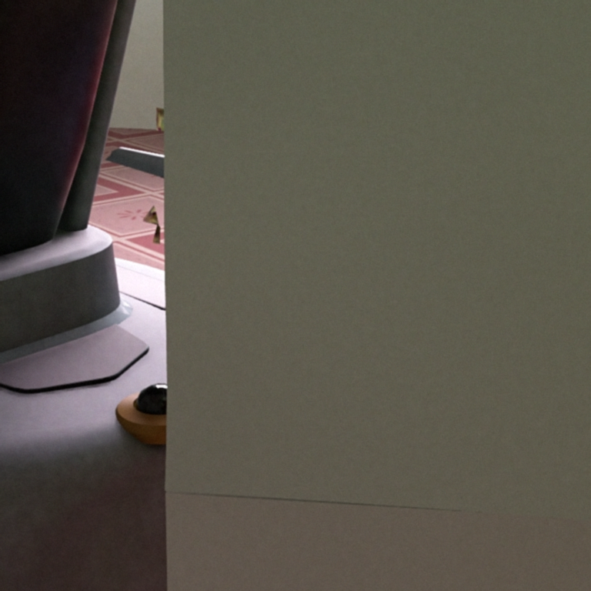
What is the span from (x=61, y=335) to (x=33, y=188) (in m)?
0.131

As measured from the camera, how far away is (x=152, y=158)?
3.734 ft

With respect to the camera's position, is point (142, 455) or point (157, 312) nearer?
point (142, 455)

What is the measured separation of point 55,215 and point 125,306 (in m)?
0.117

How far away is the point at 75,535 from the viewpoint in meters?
0.846

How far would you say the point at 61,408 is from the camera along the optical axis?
90.3 centimetres

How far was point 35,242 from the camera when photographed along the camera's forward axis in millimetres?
1031

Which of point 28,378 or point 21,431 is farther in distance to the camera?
point 28,378

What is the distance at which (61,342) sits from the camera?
3.324 feet

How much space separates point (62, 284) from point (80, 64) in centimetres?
19.5

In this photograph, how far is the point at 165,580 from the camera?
91.1cm

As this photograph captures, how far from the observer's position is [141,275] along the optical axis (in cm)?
118.8

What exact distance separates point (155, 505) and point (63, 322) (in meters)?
0.213

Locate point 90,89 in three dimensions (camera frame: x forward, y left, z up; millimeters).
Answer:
(955, 167, 168)

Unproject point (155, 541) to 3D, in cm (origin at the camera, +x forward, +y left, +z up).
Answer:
(89.2, 10.6, -18.7)

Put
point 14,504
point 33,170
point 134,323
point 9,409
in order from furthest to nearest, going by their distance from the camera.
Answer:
point 134,323 > point 33,170 > point 9,409 > point 14,504

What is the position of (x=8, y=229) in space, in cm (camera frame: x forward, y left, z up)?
(99.0, 24.3, 5.6)

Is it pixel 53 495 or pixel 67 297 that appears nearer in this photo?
pixel 53 495

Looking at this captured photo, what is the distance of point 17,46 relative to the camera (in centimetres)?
86.9

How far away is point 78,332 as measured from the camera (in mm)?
1029

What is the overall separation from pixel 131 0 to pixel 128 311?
0.939 feet

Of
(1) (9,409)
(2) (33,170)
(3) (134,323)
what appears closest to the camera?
(1) (9,409)

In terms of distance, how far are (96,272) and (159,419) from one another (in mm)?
210
